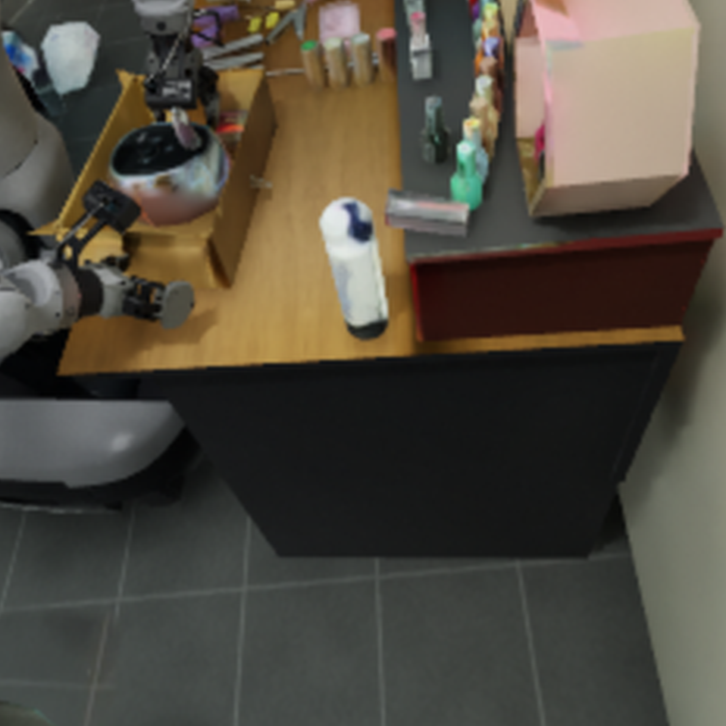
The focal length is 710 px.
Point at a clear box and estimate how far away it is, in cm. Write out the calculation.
Position in the image: (395, 208)
Edge pixels: (385, 206), (468, 218)
Size in the image = √((468 - 385)² + (218 - 206)²) = 84 px
Real size ≈ 8.4 cm
Distance from the camera = focal length × real size / size in the image = 710 × 8.4 / 84 = 71.0 cm
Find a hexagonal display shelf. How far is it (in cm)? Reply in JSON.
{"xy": [633, 57], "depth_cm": 54.5}
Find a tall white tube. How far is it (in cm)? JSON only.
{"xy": [370, 308], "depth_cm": 81.2}
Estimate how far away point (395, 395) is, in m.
0.942
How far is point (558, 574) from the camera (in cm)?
142.3
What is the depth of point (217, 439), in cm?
108.9
